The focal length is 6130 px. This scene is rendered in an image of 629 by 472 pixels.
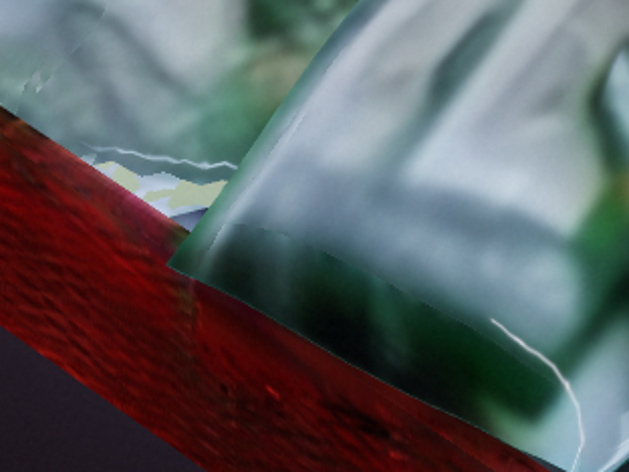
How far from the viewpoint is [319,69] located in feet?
4.022

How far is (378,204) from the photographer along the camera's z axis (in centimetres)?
117.9

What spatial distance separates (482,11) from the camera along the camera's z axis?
3.955ft

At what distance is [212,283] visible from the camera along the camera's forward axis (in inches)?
47.39

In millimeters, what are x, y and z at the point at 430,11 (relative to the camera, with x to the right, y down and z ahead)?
(23, -44, 1215)

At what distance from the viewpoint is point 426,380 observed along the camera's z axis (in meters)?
1.164

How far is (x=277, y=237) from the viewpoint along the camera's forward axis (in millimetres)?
1190

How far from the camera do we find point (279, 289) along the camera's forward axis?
3.903 feet

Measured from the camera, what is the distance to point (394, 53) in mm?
1211

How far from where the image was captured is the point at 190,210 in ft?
4.207
